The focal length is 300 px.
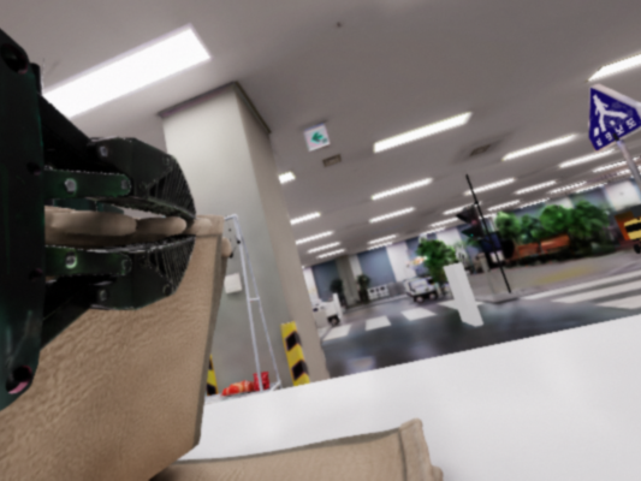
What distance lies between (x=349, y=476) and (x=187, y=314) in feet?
0.52

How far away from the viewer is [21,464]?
0.426 ft

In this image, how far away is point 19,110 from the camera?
0.195ft

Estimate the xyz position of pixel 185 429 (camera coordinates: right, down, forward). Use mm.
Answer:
(-113, 157, 239)

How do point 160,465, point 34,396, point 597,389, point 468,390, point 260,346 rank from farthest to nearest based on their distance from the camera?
point 260,346 > point 468,390 > point 597,389 > point 160,465 > point 34,396

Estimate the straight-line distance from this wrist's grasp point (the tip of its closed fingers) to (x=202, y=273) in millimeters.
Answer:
59

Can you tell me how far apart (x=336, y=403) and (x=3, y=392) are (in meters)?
0.33

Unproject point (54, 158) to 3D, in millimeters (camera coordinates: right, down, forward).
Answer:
(-84, -26, 87)

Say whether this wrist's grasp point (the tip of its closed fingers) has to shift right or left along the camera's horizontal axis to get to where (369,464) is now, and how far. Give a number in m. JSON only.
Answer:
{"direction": "right", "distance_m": 0.122}

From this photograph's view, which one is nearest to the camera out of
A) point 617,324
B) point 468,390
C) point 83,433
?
point 83,433

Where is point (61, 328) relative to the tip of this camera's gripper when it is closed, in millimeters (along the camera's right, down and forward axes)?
(8, 37, -104)

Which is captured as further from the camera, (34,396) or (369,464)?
(369,464)

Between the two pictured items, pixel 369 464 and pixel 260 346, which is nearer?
pixel 369 464

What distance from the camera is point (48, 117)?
0.08 metres

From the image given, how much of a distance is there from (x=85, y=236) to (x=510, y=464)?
262mm

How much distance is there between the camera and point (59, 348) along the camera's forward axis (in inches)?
5.65

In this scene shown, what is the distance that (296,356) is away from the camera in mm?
1925

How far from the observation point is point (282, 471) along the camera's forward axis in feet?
0.68

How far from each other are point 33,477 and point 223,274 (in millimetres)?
166

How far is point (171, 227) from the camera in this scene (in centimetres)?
15.8

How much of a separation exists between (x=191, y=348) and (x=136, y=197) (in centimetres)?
16.1

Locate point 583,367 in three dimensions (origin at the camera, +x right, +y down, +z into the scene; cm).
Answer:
(23.8, 11.6, 28.6)

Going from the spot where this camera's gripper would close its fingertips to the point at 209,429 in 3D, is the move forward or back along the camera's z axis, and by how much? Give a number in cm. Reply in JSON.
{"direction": "forward", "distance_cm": 15.1}

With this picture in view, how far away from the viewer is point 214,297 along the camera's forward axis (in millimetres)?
257

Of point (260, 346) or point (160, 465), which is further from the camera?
point (260, 346)

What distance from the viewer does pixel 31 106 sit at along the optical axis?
0.204 feet

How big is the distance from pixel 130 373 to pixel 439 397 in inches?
10.54
